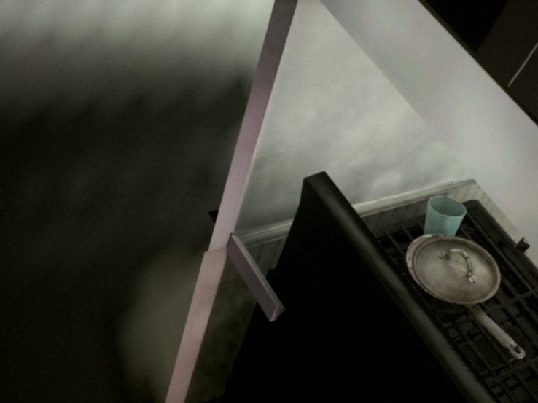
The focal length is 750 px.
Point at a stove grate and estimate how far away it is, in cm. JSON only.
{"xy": [474, 205], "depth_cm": 195.6}
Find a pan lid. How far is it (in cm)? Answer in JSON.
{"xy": [441, 266], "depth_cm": 161.0}
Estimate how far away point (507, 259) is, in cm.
190.2
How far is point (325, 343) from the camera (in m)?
1.546
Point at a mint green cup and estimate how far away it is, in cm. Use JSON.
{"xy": [443, 221], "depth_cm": 168.9}
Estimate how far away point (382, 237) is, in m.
1.781
